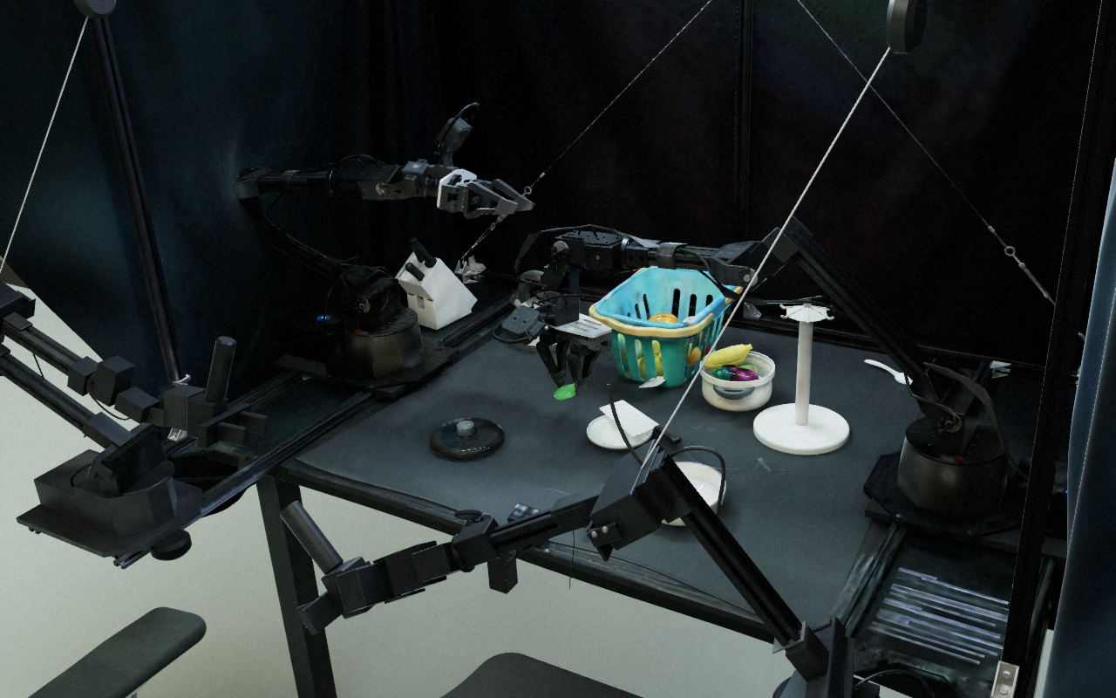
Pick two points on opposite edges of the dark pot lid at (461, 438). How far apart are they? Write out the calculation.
Actual size ≈ 11.3 cm
Edges: (430, 438), (504, 438)
Size in the image = 504 − 430 = 74 px
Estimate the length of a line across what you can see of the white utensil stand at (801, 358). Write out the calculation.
Actual size ≈ 21.4 cm
Edges: (801, 305), (801, 454)
Size in the image = 454 − 305 = 149 px
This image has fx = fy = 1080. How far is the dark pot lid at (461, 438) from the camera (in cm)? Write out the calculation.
Distance = focal length × actual size / size in the image = 1080 × 11.3 / 74 = 164.9 cm
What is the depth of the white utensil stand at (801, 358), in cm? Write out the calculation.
Distance = focal length × actual size / size in the image = 1080 × 21.4 / 149 = 155.1 cm
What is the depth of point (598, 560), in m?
1.35
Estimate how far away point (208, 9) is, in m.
1.58
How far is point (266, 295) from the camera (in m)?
1.81
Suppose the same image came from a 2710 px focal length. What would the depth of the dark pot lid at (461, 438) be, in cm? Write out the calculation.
Distance = focal length × actual size / size in the image = 2710 × 11.3 / 74 = 413.8 cm
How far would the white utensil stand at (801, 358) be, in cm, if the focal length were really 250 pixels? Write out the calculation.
Distance = focal length × actual size / size in the image = 250 × 21.4 / 149 = 35.9 cm
